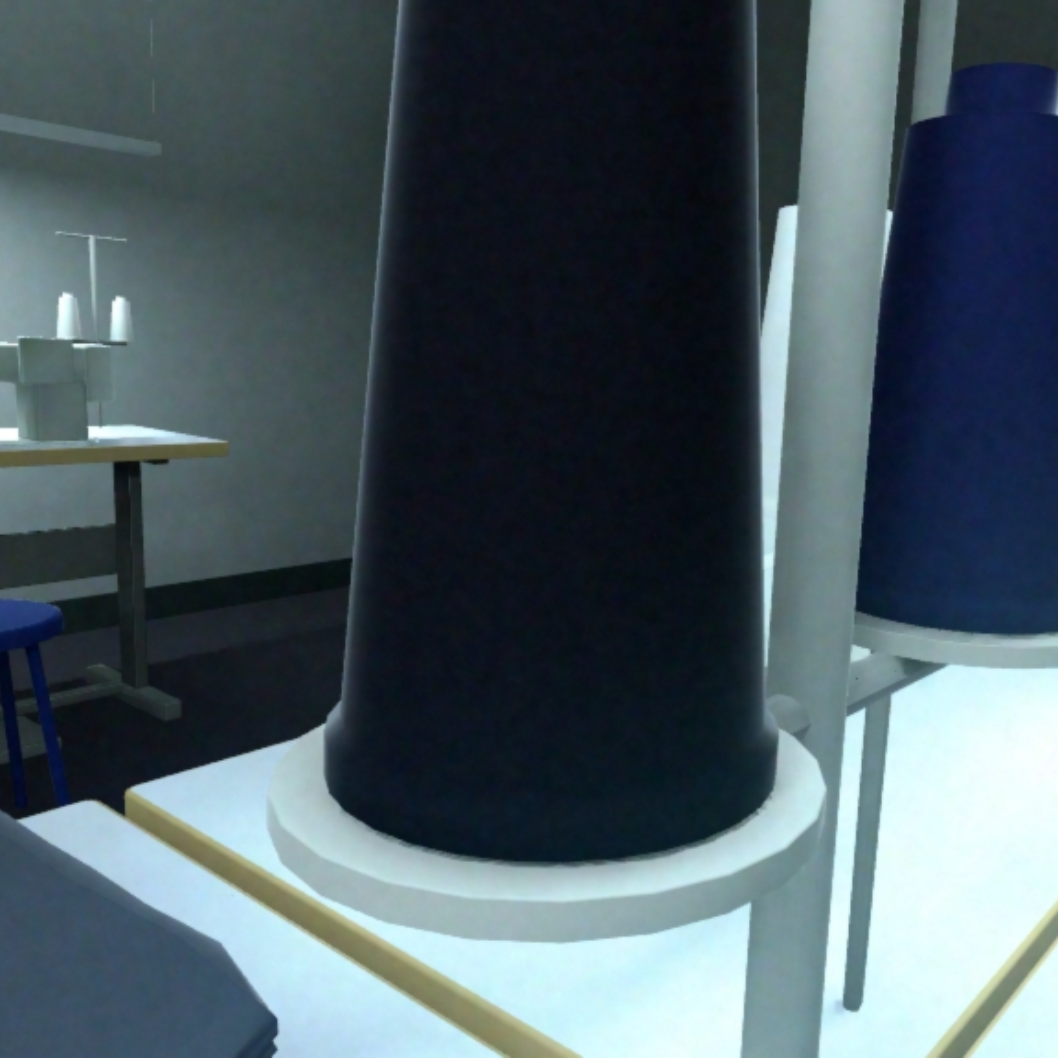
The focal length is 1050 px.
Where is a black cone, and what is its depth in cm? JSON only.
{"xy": [555, 405], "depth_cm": 11.5}
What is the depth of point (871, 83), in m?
0.179
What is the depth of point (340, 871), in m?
0.117
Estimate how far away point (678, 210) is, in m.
0.117
